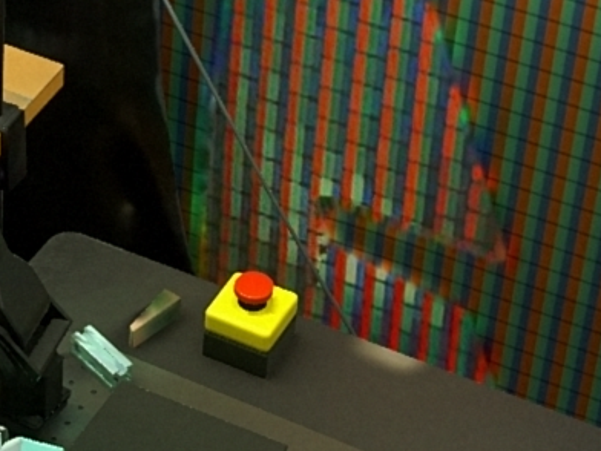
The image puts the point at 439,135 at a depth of 3.26 m.
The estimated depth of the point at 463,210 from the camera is 3.31 m.
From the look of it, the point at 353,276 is 3.45 m from the camera.
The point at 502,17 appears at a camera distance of 3.12 m.
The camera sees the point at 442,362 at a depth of 3.47 m.
